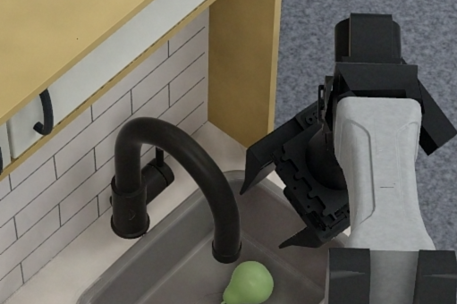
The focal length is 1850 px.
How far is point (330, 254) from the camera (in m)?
1.29
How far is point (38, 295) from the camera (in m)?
1.69
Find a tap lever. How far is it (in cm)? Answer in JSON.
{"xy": [165, 173], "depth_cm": 172.0}
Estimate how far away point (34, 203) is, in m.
1.62
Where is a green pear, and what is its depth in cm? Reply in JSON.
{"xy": [250, 279], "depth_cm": 174.2}
